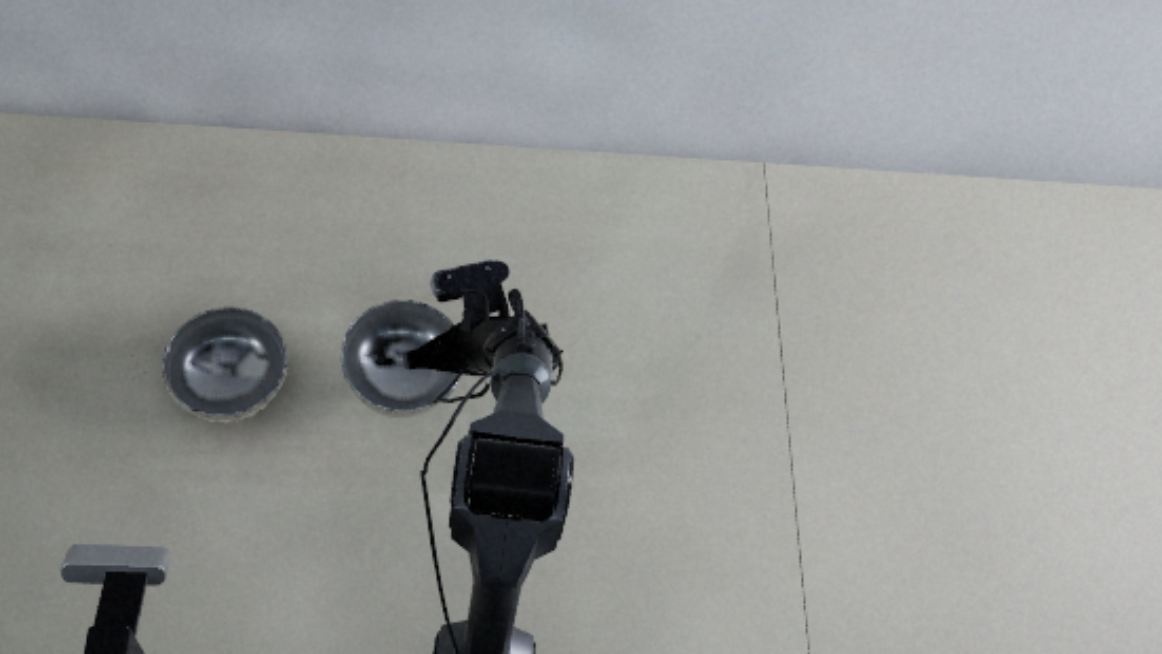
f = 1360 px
In the real world, how wide is the steel bowl at (235, 353)?
I'd put it at 0.14 m.
Work out how far the steel bowl at (235, 353) is from the camera's viewpoint.
Close to 1.61 m.
